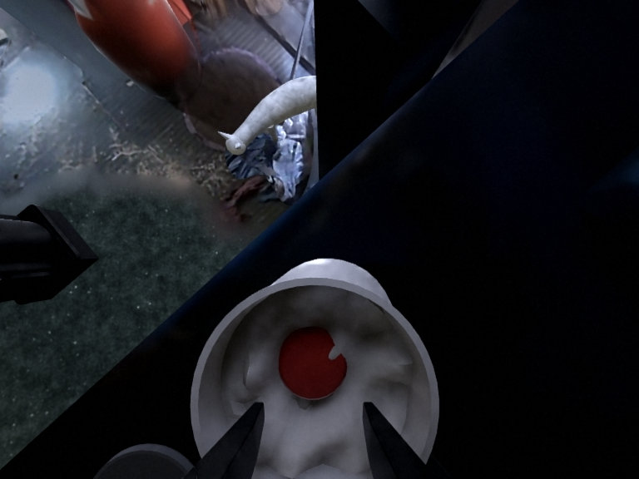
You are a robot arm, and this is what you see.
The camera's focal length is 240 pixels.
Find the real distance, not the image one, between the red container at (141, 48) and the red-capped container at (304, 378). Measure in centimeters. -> Around 115.4 cm.
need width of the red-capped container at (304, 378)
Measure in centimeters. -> Best guess: 3.3 cm.
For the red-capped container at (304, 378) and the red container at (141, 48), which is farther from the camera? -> The farther one is the red container.
